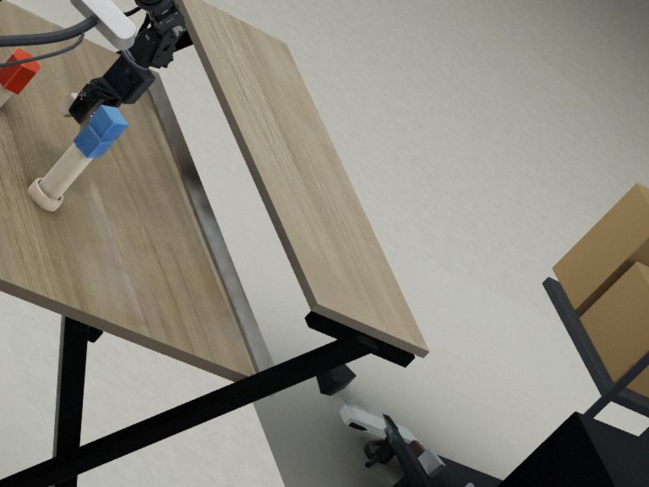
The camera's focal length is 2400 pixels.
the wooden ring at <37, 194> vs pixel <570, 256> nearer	the wooden ring at <37, 194>
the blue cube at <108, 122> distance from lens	2.9 m
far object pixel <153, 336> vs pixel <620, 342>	pixel <620, 342>
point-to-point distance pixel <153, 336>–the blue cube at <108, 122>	0.3 m
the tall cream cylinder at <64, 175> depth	2.9 m
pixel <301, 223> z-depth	3.1 m
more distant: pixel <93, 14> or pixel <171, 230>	pixel <171, 230>
